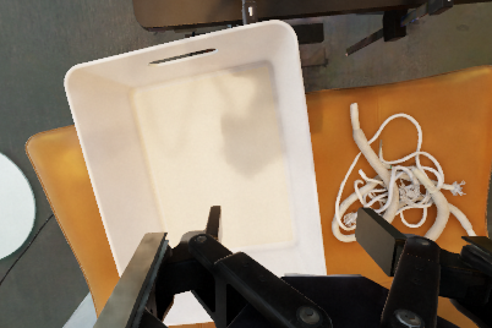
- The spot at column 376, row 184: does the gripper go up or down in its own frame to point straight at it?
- Down.
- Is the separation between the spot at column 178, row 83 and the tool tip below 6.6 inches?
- Nope.
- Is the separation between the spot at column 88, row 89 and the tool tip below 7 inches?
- Nope.
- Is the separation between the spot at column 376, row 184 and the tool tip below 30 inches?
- Yep.
